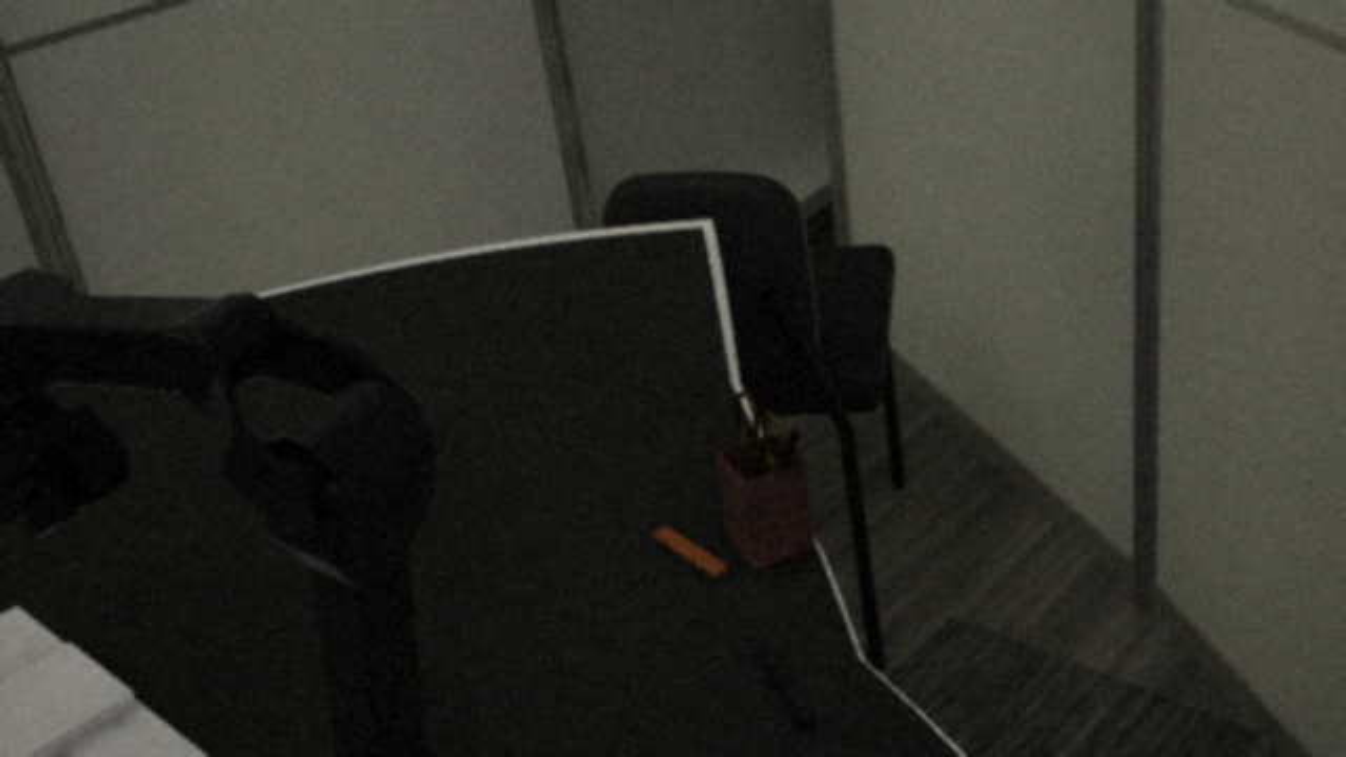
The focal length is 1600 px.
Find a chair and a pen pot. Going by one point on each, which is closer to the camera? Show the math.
Chair: pixel (802, 352), depth ~ 209.8 cm
Pen pot: pixel (777, 530), depth ~ 126.8 cm
Depths: 126.8 < 209.8
Closer to the camera: pen pot
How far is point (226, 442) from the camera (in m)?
0.74
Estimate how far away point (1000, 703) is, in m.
2.21
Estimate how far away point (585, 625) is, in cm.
124.1
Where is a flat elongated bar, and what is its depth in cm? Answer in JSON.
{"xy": [705, 560], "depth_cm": 128.3}
